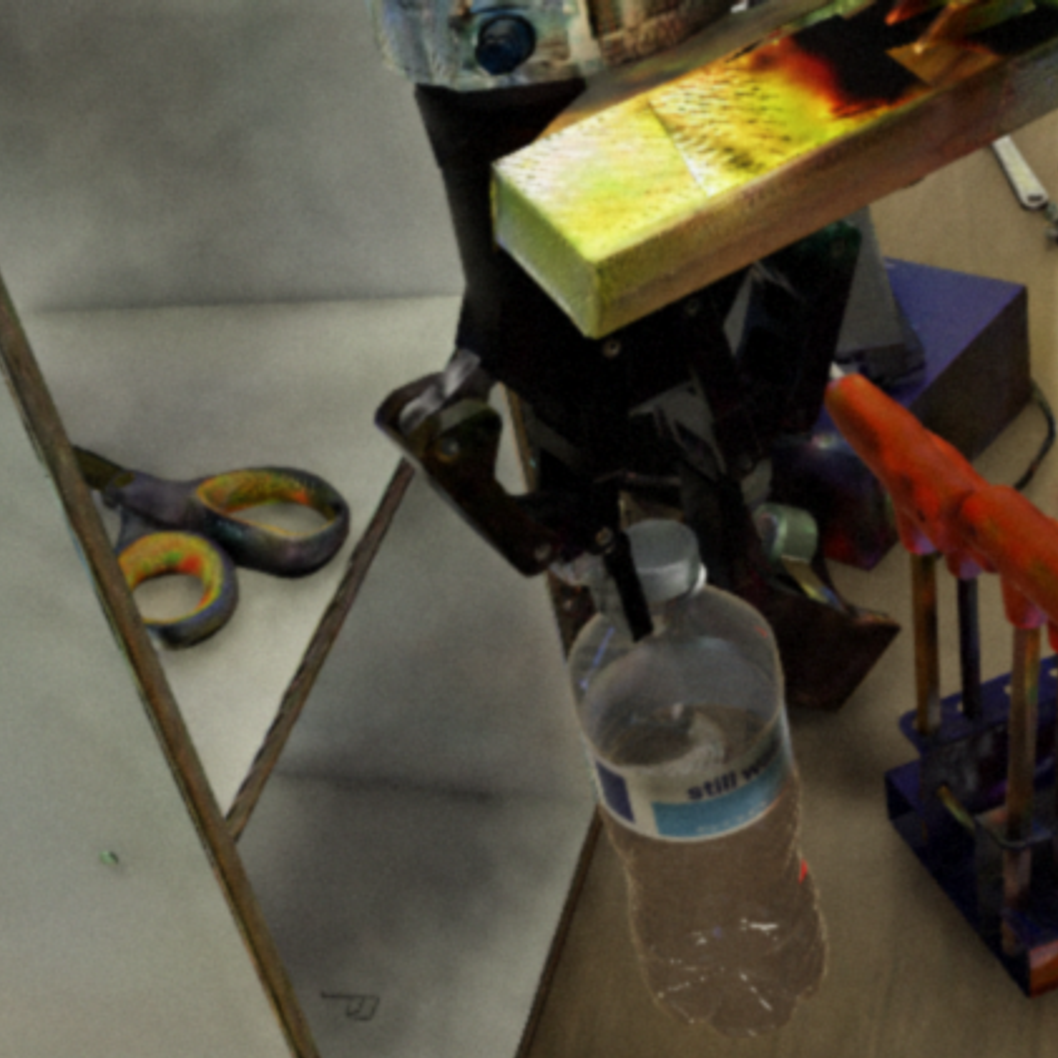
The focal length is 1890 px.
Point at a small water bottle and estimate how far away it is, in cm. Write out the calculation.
Location: (712, 913)
Edges: (608, 833), (799, 784)
Size in the image = √((799 − 608)² + (833 − 784)²) = 197 px
Actual size ≈ 6.1 cm
Depth = focal length × actual size ÷ size in the image = 1890 × 6.1 ÷ 197 = 58.5 cm
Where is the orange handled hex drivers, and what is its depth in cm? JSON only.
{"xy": [988, 516], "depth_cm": 69.0}
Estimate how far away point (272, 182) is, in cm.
75.9
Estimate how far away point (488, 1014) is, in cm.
86.1
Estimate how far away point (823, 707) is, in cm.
96.1
